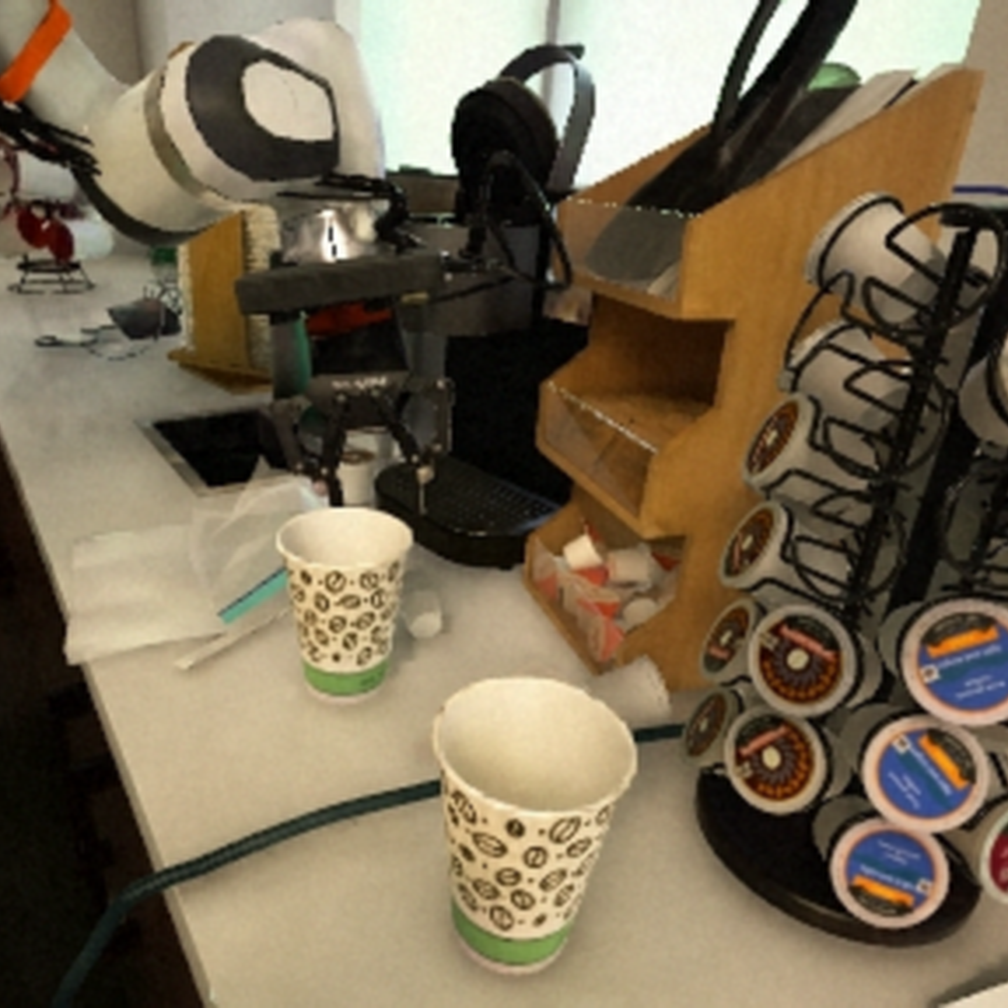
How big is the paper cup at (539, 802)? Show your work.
Actual span ≈ 12.9 cm
Endpoints: (525, 676), (557, 955)
Span in pixels = √((557 − 525)² + (955 − 676)²) = 281 px
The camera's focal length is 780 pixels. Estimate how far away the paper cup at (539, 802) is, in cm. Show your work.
Depth = focal length × actual span / span in pixels = 780 × 12.9 / 281 = 35.8 cm
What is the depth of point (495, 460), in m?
0.81
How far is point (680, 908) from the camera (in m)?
0.40
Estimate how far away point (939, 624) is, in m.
0.31
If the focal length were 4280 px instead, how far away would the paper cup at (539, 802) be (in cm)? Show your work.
Depth = focal length × actual span / span in pixels = 4280 × 12.9 / 281 = 196.5 cm
